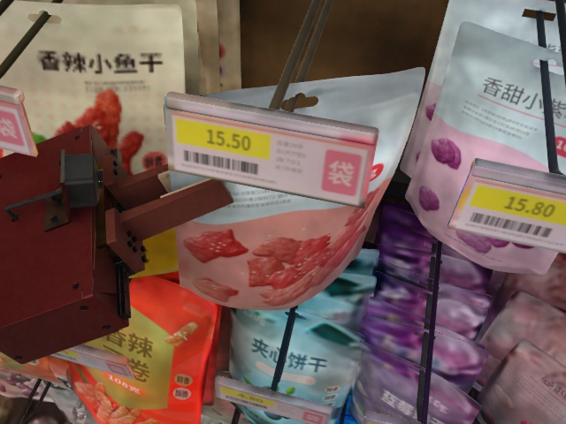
1. Along the viewing direction, how far away is pixel column 27, row 7? [cm] Roughly is fine. Just the number.
42
2. What's the depth to pixel column 438, row 34? [cm] Roughly is fine. Just the number.
59
3. is the camera less than 130 centimetres away from pixel column 255, row 62
Write 1 for yes and 0 for no.
1
4. Tell me the distance between pixel column 363, row 407 and pixel column 348, row 423. [cm] Roughly is fine. Just the number.
22
5. How long would a straight line from pixel column 477, row 56 to pixel column 255, row 62 be? [cm] Roughly is fine. Just the number.
28
6. How far from the camera would you say pixel column 359, row 26 is? [cm] Roughly is fine. Just the number.
60
7. Hey, which is nearer the camera, pixel column 477, row 56 or pixel column 363, row 407?
pixel column 477, row 56
